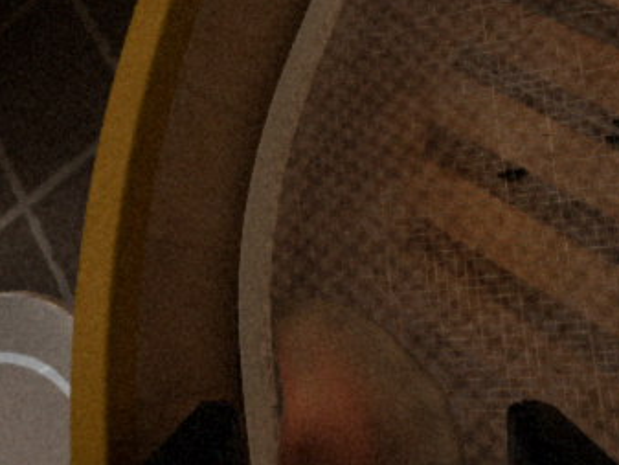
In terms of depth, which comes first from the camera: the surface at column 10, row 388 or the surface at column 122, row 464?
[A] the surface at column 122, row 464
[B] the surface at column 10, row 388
A
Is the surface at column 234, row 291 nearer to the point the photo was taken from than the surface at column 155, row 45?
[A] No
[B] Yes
A
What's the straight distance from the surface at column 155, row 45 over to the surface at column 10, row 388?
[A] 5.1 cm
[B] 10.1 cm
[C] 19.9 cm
B
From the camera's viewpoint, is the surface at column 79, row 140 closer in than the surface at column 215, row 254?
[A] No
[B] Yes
A
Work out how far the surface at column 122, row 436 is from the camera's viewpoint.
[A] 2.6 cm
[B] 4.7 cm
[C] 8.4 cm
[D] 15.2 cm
C
